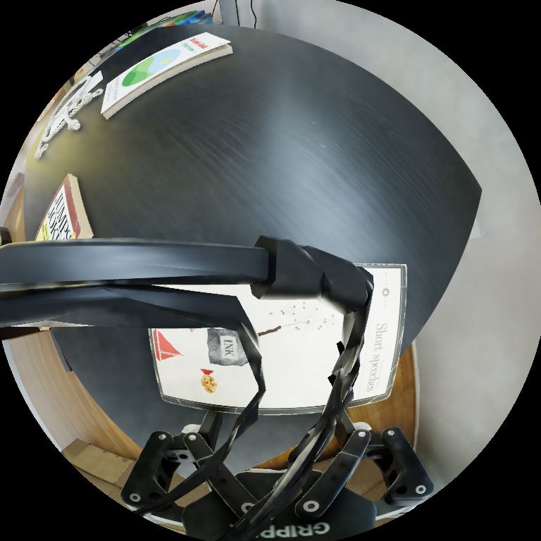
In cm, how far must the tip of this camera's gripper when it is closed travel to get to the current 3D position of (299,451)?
12.8

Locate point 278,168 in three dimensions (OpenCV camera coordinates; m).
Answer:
(0.006, -0.074, 0.127)

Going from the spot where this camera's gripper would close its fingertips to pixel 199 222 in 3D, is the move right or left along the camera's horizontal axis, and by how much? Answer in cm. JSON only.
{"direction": "left", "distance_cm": 5.5}

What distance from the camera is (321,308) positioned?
108 millimetres

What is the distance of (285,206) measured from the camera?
12.6cm

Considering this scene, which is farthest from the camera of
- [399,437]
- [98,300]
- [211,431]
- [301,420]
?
[301,420]

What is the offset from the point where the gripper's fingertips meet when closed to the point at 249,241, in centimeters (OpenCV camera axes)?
(-1.8, -13.1, -0.7)

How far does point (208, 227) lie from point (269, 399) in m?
0.124

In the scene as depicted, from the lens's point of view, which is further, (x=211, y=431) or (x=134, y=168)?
(x=134, y=168)

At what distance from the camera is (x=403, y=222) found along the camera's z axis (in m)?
0.126

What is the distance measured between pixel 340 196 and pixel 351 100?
0.125 m

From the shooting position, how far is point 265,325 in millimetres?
108

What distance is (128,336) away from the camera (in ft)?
0.409

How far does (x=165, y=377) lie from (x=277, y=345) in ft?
0.278

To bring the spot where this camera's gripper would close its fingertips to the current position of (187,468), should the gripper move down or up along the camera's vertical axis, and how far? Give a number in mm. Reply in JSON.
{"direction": "down", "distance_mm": 120}

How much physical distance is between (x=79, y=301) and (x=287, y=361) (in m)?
0.112

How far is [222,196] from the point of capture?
0.415ft

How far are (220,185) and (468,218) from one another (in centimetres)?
25.6

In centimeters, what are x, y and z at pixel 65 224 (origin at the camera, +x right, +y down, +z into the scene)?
(-20.9, -4.7, 11.1)

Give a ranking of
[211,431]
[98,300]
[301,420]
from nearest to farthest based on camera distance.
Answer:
[98,300], [211,431], [301,420]

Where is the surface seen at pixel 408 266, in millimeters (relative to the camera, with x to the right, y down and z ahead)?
(110, -3, 125)

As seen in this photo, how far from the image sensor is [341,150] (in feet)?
0.417

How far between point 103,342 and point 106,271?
196mm

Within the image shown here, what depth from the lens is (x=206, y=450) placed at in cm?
6.7

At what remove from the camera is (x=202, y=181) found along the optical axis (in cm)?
12.7

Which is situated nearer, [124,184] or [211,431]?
[211,431]
